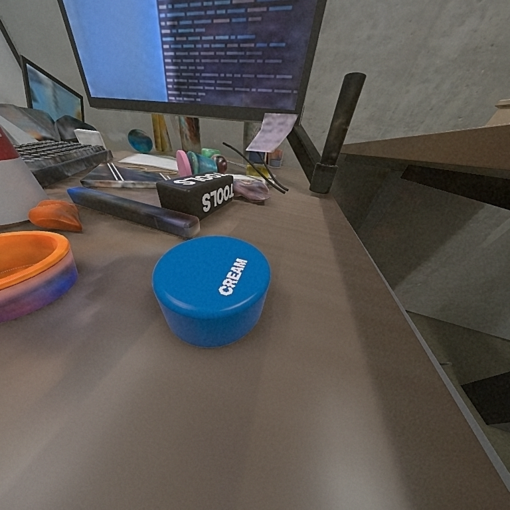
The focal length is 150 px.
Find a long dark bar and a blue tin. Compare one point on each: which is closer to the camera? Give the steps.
Long dark bar: pixel (159, 214), depth ≈ 14.6 cm
Blue tin: pixel (200, 280), depth ≈ 6.9 cm
Depths: 6.9 < 14.6
Answer: blue tin
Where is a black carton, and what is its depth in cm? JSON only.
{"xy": [204, 203], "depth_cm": 17.6}
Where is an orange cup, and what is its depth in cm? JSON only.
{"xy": [22, 246], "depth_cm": 9.3}
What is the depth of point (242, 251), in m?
0.09
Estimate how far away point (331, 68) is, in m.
0.59
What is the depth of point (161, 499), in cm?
4.4
